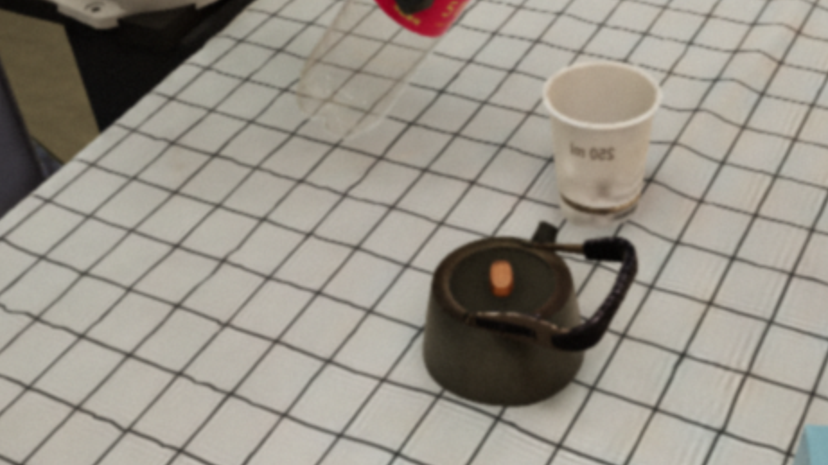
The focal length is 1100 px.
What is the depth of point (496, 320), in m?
0.581
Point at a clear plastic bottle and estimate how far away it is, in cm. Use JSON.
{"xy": [342, 61], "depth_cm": 69.5}
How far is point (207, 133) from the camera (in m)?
0.830
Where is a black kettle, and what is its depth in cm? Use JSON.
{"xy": [476, 356], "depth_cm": 60.2}
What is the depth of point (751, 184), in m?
0.757
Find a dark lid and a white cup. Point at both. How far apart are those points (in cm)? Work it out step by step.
Dark lid: pixel (534, 284), depth ≈ 61.6 cm
White cup: pixel (618, 135), depth ≈ 67.0 cm
Difference in the image plane ≈ 11.0 cm
Depth difference = 67.0 - 61.6 = 5.4 cm
Total distance = sqrt(difference in the image plane^2 + depth difference^2) = sqrt(11.0^2 + 5.4^2) = 12.3 cm
